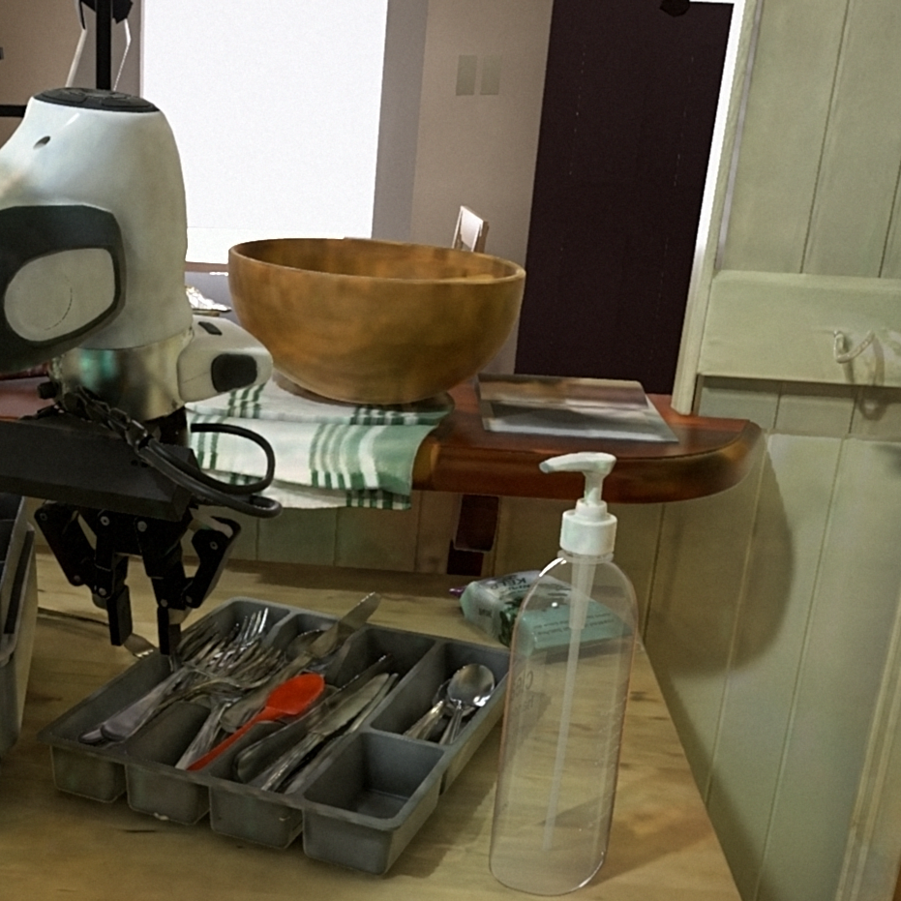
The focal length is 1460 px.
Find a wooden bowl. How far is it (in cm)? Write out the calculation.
Pixel: (407, 322)
Endpoints: (235, 312), (511, 331)
Size in the image = sqrt((511 - 235)^2 + (331 - 312)^2) = 277 px
Real size ≈ 25.0 cm
Distance = focal length * real size / size in the image = 1460 * 25.0 / 277 = 131.8 cm
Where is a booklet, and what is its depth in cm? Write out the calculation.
Pixel: (550, 411)
Endpoints: (477, 401), (658, 412)
Size in the image = sqrt((658 - 477)^2 + (412 - 401)^2) = 181 px
Real size ≈ 17.5 cm
Distance = focal length * real size / size in the image = 1460 * 17.5 / 181 = 141.2 cm
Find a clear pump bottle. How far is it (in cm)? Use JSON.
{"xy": [556, 665], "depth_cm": 83.2}
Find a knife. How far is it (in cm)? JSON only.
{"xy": [253, 758], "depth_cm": 96.8}
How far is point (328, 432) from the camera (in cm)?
126.7
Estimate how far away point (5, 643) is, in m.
0.978
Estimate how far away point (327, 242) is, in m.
1.473
